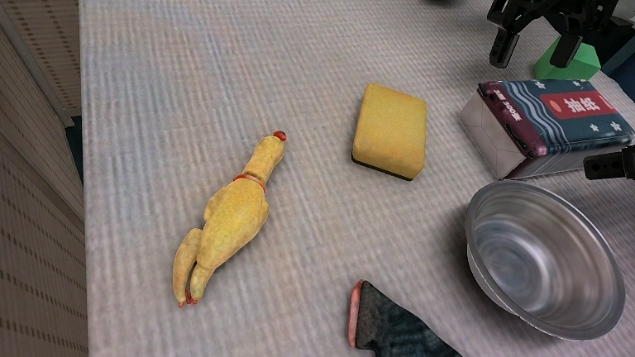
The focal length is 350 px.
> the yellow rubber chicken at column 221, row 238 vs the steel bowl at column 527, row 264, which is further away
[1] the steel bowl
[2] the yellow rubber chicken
1
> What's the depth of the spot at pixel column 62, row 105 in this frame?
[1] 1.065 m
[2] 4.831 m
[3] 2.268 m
1
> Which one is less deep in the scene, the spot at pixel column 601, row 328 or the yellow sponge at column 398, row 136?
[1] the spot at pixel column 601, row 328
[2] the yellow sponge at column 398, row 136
1
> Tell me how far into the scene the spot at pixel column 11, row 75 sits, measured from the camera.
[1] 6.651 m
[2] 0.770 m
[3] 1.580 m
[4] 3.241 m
2
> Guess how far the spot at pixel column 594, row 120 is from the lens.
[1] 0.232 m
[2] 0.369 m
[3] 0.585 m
2
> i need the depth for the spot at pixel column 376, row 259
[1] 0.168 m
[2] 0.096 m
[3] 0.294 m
3
